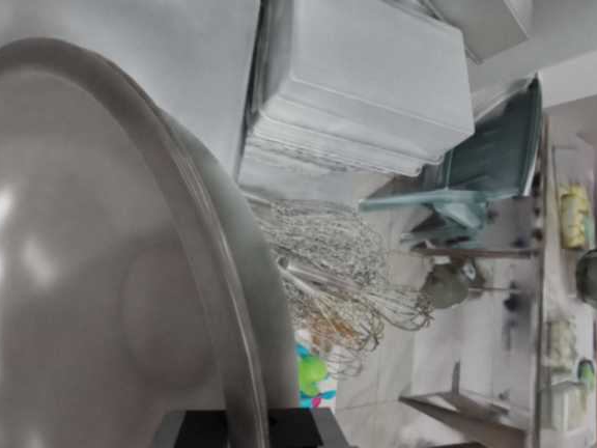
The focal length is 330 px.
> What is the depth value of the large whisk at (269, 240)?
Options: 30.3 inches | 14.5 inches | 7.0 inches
14.5 inches
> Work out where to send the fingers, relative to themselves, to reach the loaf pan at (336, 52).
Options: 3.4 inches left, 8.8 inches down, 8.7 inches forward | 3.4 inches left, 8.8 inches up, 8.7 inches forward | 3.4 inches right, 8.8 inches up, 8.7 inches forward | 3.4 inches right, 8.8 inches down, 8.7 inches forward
3.4 inches right, 8.8 inches up, 8.7 inches forward
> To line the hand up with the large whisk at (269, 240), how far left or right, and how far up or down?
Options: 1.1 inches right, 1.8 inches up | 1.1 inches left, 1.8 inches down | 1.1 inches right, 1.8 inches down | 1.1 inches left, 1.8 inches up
1.1 inches right, 1.8 inches up
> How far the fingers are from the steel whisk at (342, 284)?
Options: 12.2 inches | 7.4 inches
12.2 inches
